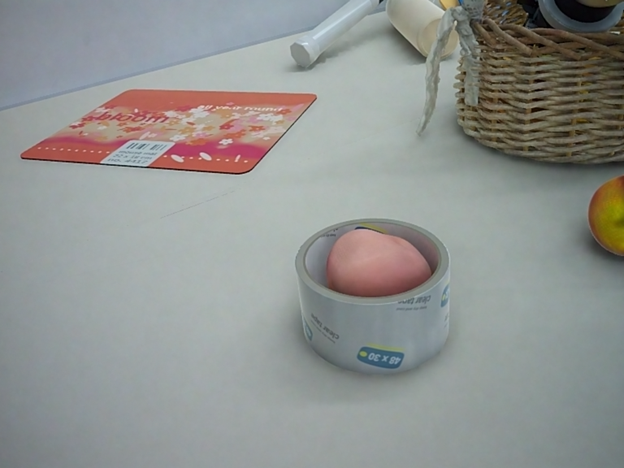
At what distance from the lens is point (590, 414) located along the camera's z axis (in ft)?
0.992

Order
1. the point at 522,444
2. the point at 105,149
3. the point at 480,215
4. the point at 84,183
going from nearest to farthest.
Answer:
the point at 522,444, the point at 480,215, the point at 84,183, the point at 105,149

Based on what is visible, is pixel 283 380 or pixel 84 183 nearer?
pixel 283 380

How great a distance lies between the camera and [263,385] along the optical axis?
13.40 inches

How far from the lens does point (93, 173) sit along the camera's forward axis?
60.3cm

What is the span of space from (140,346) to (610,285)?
29.0 centimetres

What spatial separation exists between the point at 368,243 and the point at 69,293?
222 millimetres

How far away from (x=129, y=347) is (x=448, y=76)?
0.519 metres

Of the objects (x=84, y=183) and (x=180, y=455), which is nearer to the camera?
(x=180, y=455)

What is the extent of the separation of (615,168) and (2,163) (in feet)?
1.916

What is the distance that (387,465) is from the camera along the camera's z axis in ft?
0.950

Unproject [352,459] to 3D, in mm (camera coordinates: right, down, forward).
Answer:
(19, 106, 294)

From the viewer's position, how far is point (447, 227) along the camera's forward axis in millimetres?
458

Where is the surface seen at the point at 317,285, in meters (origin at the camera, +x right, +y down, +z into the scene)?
(0.003, 0.027, 0.332)

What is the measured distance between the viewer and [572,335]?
35.0 cm

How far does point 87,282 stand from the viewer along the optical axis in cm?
44.3

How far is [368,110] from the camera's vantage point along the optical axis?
67.3cm
